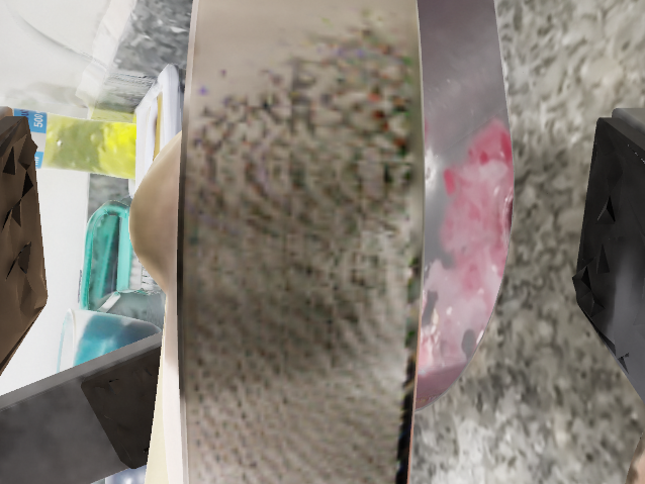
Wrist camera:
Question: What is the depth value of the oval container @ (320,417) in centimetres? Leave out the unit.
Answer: 7.6

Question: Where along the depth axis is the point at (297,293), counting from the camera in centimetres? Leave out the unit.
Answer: 7.1

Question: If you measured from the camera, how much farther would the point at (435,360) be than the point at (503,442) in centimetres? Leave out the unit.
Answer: 39.4

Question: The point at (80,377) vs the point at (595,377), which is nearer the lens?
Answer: point at (80,377)

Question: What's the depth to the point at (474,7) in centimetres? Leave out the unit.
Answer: 59.5

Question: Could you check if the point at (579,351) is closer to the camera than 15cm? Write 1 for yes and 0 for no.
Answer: 0

